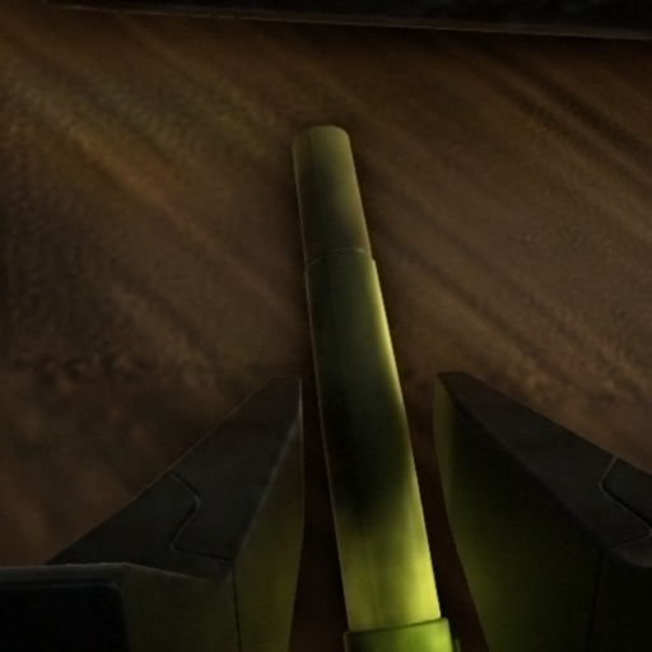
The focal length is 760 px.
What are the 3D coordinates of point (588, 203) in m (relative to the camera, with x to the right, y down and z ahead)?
(0.047, -0.022, 0.135)

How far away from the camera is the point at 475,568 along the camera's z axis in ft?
0.30

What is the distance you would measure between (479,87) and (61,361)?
0.09 m

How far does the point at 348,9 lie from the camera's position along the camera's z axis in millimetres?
130

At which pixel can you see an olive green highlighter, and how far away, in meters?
(381, 436), 0.108 meters

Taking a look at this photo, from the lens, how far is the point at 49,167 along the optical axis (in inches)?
5.41

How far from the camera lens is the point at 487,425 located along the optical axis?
86 millimetres

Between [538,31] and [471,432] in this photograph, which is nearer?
[471,432]

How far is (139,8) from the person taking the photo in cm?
13.4

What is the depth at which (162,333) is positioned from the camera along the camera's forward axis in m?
0.13

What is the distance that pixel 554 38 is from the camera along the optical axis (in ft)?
0.48

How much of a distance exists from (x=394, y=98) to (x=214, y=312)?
0.173ft

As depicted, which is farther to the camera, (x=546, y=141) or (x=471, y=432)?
(x=546, y=141)

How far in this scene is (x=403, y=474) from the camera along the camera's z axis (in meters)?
0.11

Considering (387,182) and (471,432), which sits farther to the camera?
(387,182)

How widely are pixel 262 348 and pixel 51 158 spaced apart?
2.09 inches

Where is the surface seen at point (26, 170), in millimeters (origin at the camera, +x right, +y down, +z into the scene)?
(-54, -28, 137)

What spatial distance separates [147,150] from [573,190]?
3.04 inches
